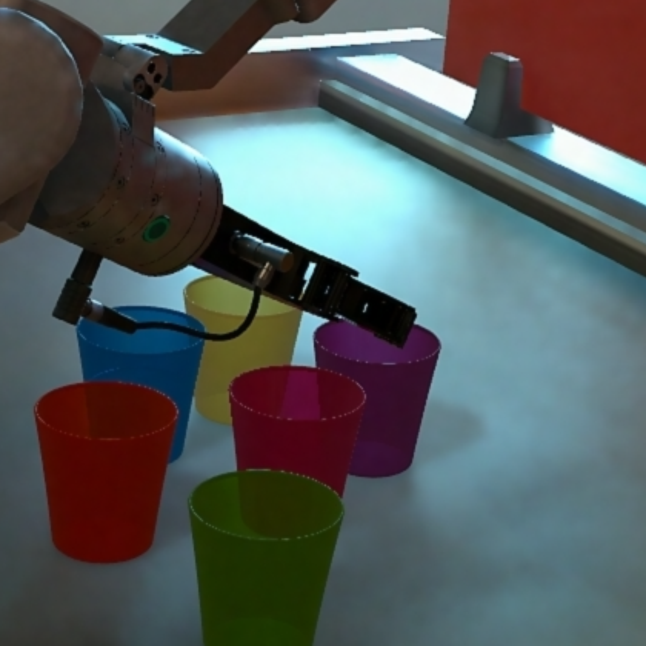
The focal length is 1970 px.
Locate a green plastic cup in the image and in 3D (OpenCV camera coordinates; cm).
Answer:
(285, 531), at (-2.0, 10.8, 102.3)

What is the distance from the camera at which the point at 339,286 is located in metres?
0.871

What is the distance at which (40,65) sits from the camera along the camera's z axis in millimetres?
678

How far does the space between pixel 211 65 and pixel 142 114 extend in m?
0.043

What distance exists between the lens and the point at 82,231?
766mm

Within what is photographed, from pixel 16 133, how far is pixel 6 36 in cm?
3.3

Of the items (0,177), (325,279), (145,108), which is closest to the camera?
(0,177)

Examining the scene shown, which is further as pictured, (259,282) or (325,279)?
(325,279)

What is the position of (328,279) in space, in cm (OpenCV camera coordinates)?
(0.2, -2.0, 87.9)

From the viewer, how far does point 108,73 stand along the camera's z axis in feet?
2.548

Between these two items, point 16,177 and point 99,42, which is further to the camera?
point 99,42

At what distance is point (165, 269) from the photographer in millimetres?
814

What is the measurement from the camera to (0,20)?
672 millimetres

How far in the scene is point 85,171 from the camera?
2.457 ft

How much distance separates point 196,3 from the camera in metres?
0.813

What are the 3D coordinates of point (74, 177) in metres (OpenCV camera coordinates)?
(-0.094, -0.055, 0.748)

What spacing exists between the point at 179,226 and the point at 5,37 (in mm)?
144
